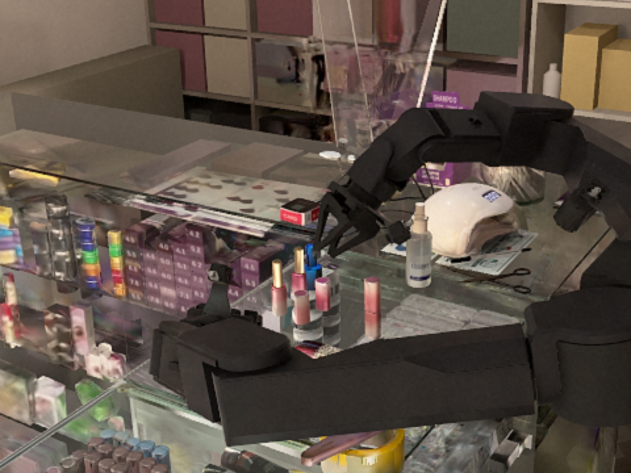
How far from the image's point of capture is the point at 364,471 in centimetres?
116.7

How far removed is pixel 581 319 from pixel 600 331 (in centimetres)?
3.4

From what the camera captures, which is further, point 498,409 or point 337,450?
point 337,450

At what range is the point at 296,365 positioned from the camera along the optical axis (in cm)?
102.5

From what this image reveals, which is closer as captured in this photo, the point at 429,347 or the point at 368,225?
the point at 429,347

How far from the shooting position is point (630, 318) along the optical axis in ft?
3.145

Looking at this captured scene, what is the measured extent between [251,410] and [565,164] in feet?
2.570

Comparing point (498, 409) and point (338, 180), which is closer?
point (498, 409)

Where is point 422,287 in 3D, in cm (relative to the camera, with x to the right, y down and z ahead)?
(18.5, 8.7, 167.8)

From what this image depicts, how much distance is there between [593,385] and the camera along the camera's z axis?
37.87 inches

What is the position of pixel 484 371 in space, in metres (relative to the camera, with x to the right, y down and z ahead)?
(0.171, 0.136, 0.984)

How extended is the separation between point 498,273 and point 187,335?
2.506ft

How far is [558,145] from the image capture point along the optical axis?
156.1cm

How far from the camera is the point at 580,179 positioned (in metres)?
1.460

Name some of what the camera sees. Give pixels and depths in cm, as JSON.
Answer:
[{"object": "white uv nail lamp", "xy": [467, 216], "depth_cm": 179.1}]

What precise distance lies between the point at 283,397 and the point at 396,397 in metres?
0.118

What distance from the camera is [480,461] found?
5.376ft

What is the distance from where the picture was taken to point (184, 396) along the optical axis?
3.922 ft
